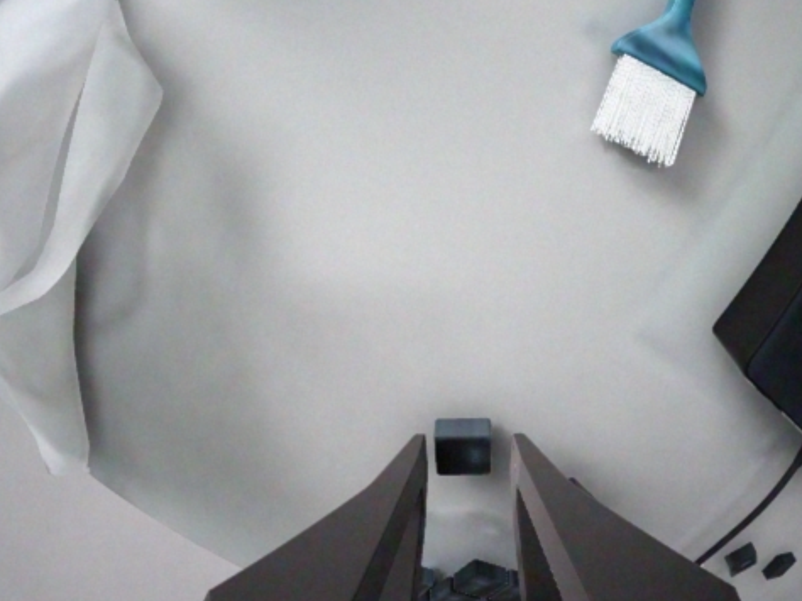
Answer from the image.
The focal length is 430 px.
**Is the spot at pixel (x=296, y=429) on the gripper's right or left side?**
left

**If I'm looking through this camera, how far away is the spot at pixel (x=296, y=429)?**
12.3 cm

**Shift the hand to face the spot at pixel (x=126, y=263): how much over and up or down?**
10.3 cm left; 5.1 cm up

**how far ahead of the gripper tips is the spot at pixel (x=296, y=263) along its axis**
0.9 cm

**tcp to the spot at pixel (x=126, y=263) along the approach axis, how far**
0.8 cm

**Tell me if the tool tip is pointed at the spot at pixel (x=296, y=263) with no more than 4 cm of miss. Reply YES or NO.**
NO

